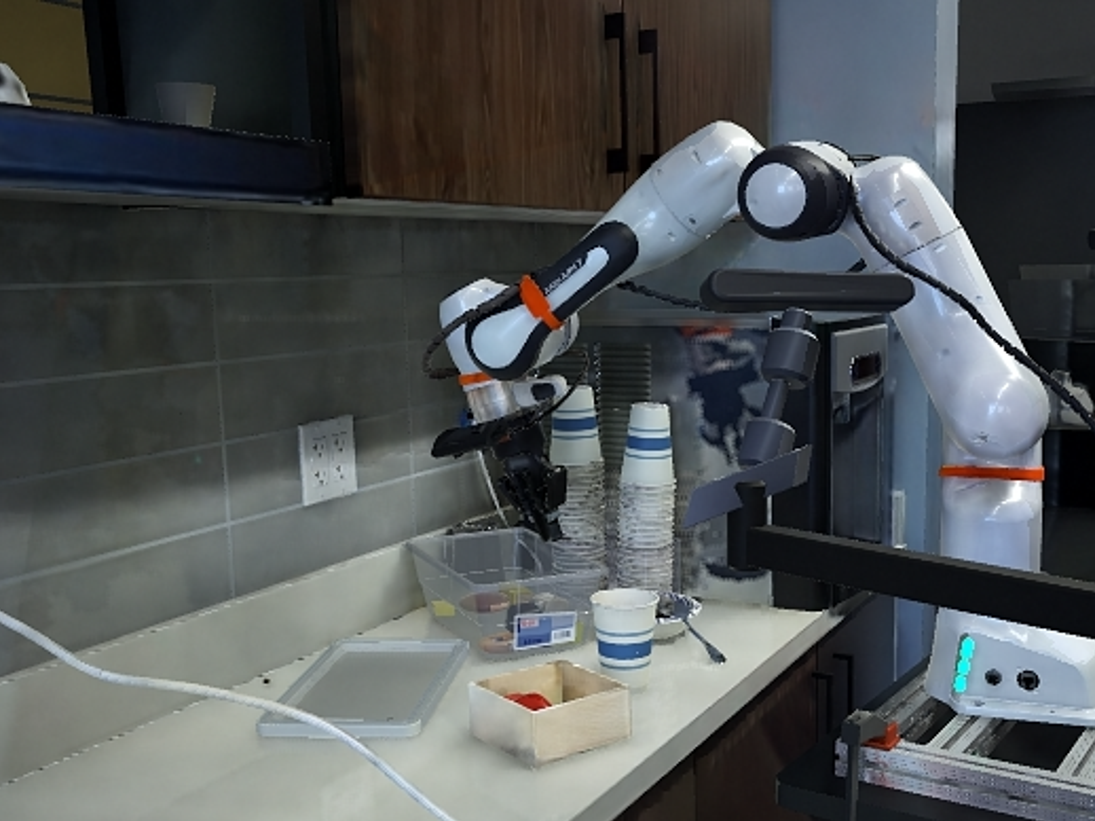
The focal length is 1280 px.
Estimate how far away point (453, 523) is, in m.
2.122
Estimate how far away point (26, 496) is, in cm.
139.0
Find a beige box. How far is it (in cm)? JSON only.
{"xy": [584, 714], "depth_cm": 140.5}
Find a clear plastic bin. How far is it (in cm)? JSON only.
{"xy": [491, 601], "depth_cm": 170.8}
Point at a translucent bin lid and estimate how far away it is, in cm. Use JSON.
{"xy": [404, 701], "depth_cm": 158.0}
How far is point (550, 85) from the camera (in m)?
1.650
